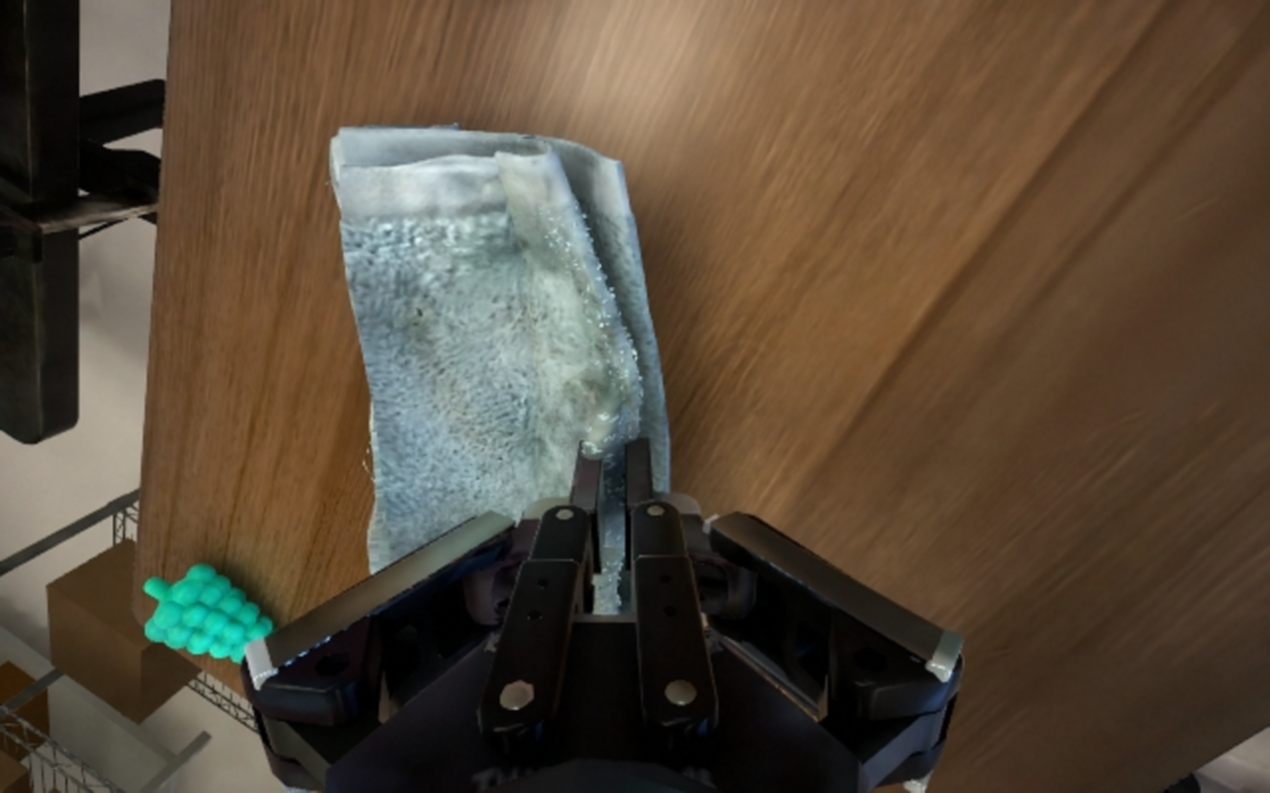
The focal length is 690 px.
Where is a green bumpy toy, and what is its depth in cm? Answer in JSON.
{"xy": [209, 617], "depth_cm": 35.6}
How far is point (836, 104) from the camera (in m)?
0.193
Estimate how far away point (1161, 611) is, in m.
0.219
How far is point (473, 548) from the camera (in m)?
0.149
